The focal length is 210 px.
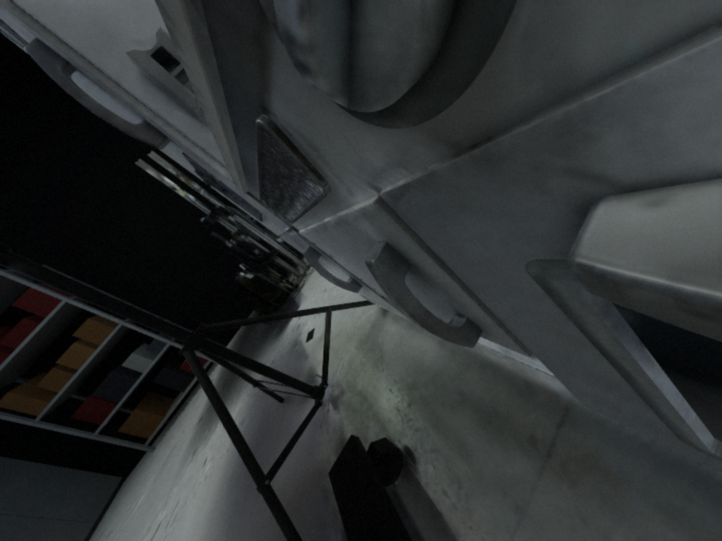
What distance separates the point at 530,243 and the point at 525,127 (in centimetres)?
3.9

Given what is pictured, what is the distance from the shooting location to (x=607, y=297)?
42mm

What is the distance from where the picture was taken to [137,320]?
0.40 meters

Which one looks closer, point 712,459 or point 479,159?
point 479,159

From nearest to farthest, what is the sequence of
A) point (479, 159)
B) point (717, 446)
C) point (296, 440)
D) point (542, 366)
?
point (479, 159) < point (717, 446) < point (542, 366) < point (296, 440)

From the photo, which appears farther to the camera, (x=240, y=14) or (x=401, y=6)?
(x=240, y=14)

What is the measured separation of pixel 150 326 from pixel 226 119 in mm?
471

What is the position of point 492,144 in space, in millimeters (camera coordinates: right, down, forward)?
(30, -29, 49)

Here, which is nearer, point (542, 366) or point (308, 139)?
point (308, 139)

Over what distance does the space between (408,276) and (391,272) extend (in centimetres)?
4.0

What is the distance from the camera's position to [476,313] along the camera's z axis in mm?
152

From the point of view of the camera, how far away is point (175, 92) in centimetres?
23.0

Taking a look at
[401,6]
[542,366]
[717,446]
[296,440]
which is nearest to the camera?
[401,6]

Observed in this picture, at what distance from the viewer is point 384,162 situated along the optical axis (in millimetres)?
79

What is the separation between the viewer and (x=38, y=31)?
0.20m

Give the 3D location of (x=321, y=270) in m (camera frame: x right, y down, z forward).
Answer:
(-0.068, -0.001, 0.367)

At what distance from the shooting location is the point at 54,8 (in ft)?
0.66

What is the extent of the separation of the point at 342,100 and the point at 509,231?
0.203 feet

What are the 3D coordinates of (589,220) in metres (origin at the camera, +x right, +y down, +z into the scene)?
(0.047, -0.010, 0.044)

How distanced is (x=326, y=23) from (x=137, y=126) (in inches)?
14.38

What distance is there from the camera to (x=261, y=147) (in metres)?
0.12

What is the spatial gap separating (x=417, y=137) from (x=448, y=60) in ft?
0.07

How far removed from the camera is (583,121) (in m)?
0.04
